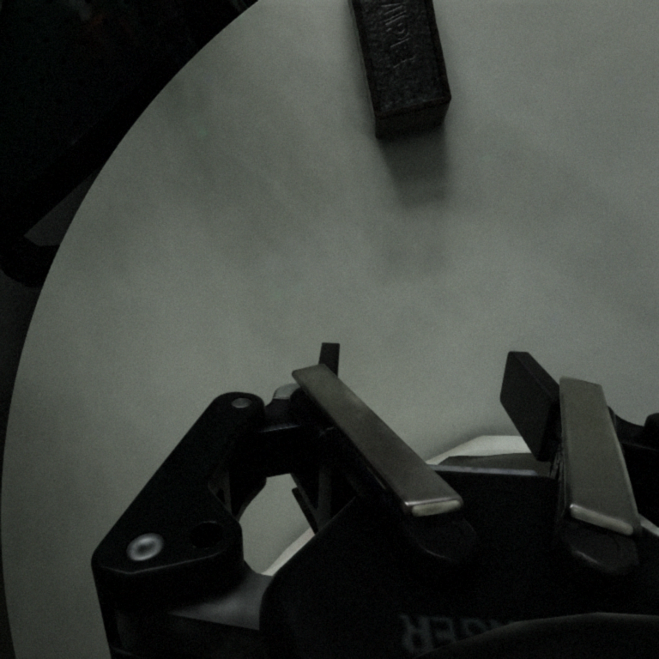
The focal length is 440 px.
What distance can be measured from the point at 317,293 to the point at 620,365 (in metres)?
0.208

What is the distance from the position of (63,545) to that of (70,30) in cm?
43.0

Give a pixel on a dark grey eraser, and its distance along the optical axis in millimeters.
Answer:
[391,40], 278 millimeters

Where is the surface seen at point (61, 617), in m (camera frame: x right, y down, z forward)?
(-0.201, 0.216, 0.330)

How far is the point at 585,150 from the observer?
29.4 centimetres

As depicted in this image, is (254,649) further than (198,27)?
No

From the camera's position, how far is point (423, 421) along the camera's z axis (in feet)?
0.997

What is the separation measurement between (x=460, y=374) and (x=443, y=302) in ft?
0.167

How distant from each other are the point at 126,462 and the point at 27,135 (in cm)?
30.3

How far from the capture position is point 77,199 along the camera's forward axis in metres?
1.479

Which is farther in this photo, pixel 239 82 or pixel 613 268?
pixel 239 82

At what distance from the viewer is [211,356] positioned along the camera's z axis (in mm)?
320

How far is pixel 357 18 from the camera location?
0.279 m

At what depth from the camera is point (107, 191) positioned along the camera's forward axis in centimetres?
32.9

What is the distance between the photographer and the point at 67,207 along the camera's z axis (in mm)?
1482

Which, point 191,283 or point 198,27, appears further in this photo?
point 198,27

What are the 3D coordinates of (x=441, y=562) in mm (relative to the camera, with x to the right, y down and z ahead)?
(17, 36, 68)

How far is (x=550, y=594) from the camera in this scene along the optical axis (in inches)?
2.75
